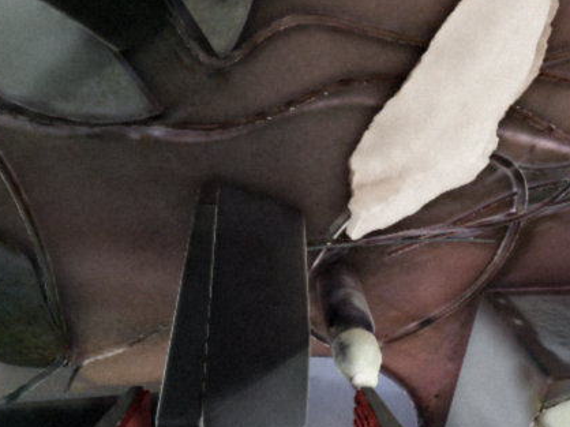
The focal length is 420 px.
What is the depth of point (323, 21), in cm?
24.5
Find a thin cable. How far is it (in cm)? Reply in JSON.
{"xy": [177, 21], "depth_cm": 23.2}
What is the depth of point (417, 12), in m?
0.25
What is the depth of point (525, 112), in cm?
27.5
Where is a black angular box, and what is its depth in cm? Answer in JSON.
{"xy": [237, 349], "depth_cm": 15.9}
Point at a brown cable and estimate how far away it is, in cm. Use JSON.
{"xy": [340, 85], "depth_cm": 26.5}
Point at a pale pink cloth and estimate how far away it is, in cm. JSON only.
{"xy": [467, 78], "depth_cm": 24.2}
